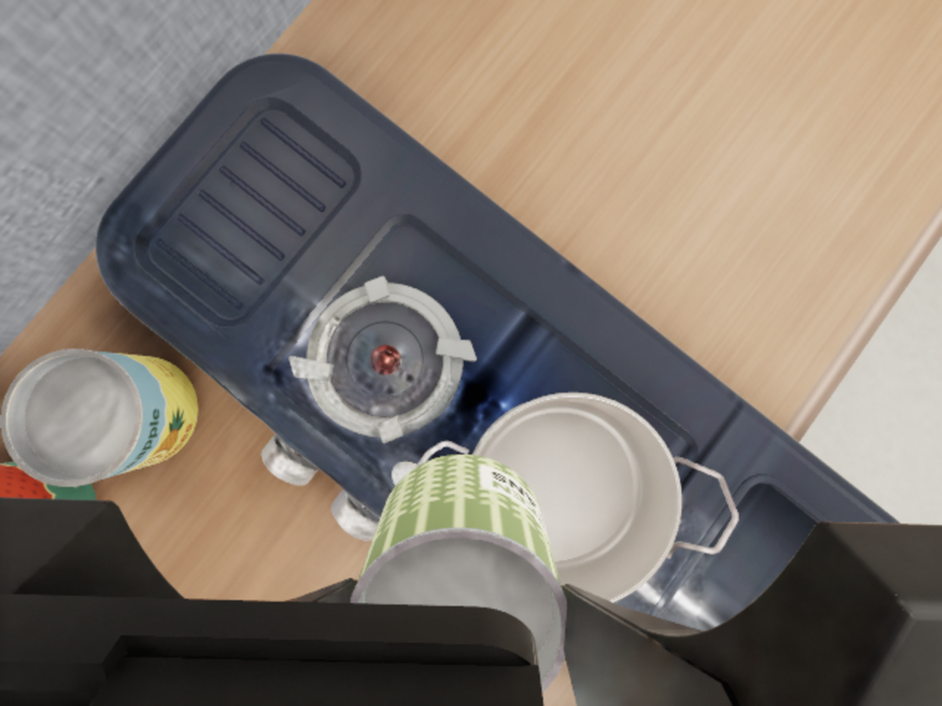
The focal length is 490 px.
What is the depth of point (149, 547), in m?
0.278
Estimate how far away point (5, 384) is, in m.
0.281
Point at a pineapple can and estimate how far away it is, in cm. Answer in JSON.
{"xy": [170, 414], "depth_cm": 25.5}
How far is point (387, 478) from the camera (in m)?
0.241
